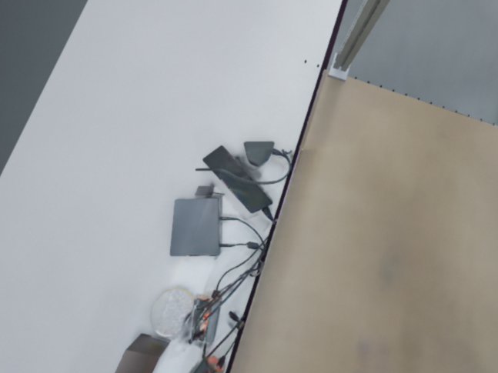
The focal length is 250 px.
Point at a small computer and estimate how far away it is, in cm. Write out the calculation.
Location: (200, 234)
Opposite edges: (195, 198), (195, 256)
Span in the image = 256 - 198 = 58 px
Physical span ≈ 14.8 cm
Distance from the camera = focal length · physical span / span in the image = 250 · 14.8 / 58 = 63.8 cm
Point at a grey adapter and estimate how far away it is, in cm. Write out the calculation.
Location: (265, 150)
Opposite edges: (246, 154), (271, 154)
Span in the image = 271 - 246 = 25 px
Physical span ≈ 7.0 cm
Distance from the camera = focal length · physical span / span in the image = 250 · 7.0 / 25 = 70.0 cm
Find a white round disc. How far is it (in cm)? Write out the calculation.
Location: (167, 311)
Opposite edges: (155, 301), (186, 322)
Span in the image = √((186 - 155)² + (322 - 301)²) = 37 px
Physical span ≈ 9.5 cm
Distance from the camera = focal length · physical span / span in the image = 250 · 9.5 / 37 = 64.2 cm
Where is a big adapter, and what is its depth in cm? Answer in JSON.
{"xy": [253, 203], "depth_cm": 65.8}
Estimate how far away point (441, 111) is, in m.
0.759
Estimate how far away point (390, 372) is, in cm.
64.7
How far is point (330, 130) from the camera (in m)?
0.733
